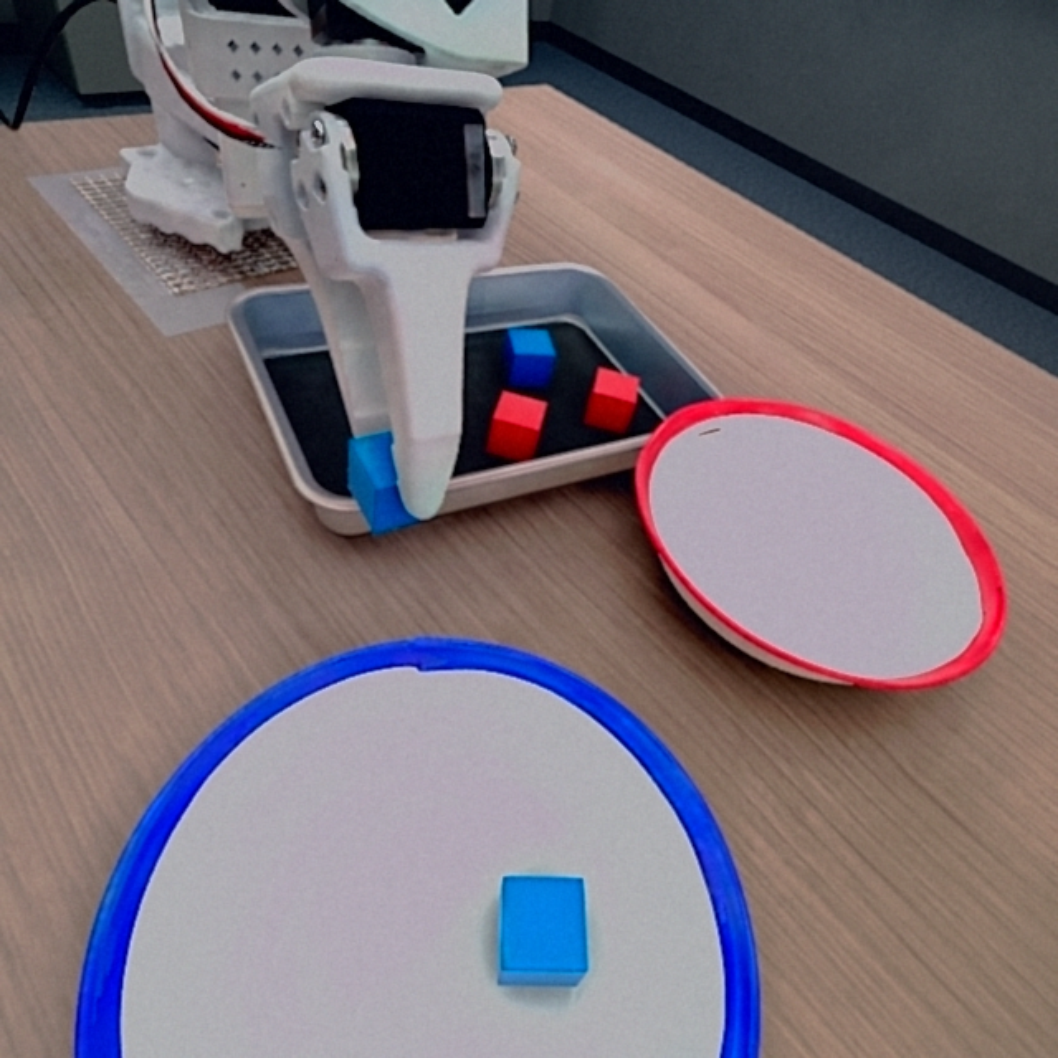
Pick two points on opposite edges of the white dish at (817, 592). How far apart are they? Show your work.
Actual size ≈ 13.9 cm
Endpoints: (638, 458), (999, 638)
Size in pixels = √((999 - 638)² + (638 - 458)²) = 403 px
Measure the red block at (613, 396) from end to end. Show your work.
Actual size ≈ 2.6 cm
Endpoints: (605, 428), (619, 373)
Size in pixels = √((619 - 605)² + (428 - 373)²) = 57 px
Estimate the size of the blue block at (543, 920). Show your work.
Actual size ≈ 2.5 cm
Endpoints: (543, 876), (543, 986)
Size in pixels = 986 - 876 = 110 px
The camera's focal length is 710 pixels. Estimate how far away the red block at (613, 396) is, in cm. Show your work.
Depth = focal length × actual size / size in pixels = 710 × 2.6 / 57 = 32.4 cm
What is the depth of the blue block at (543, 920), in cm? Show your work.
Depth = focal length × actual size / size in pixels = 710 × 2.5 / 110 = 16.1 cm
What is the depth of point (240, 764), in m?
0.173
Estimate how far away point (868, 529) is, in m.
0.302
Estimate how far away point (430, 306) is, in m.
0.163
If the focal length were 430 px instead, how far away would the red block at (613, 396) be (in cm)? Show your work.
Depth = focal length × actual size / size in pixels = 430 × 2.6 / 57 = 19.6 cm
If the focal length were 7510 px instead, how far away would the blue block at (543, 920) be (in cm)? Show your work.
Depth = focal length × actual size / size in pixels = 7510 × 2.5 / 110 = 170.7 cm
